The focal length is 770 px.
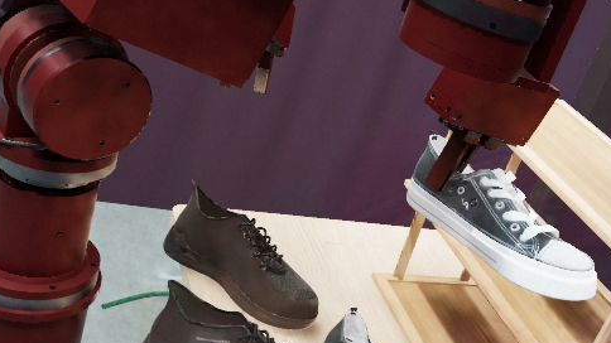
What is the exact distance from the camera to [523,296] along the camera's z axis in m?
1.009

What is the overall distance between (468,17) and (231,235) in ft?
2.480

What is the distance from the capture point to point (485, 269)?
1.049 meters

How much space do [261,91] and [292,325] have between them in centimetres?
39.9

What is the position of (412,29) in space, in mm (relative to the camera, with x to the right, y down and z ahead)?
(66, -88, 474)

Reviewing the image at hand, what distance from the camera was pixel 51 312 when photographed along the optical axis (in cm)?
83.8

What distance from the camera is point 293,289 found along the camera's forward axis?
112.0 cm

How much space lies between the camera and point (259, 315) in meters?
1.121

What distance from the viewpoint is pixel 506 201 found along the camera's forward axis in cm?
76.9

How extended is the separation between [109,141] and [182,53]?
138mm

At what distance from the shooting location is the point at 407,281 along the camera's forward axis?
1320 mm

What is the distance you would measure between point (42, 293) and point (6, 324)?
53mm

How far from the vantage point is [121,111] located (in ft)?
2.466

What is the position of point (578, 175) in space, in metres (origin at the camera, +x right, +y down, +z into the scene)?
(0.348, 0.006, 0.948)

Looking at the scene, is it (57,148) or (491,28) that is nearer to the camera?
(491,28)

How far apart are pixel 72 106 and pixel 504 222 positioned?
1.380 feet

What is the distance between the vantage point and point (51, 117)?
0.717 meters

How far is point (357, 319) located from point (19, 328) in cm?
43.3

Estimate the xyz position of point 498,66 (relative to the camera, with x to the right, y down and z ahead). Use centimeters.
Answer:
(11.7, -6.4, 46.0)
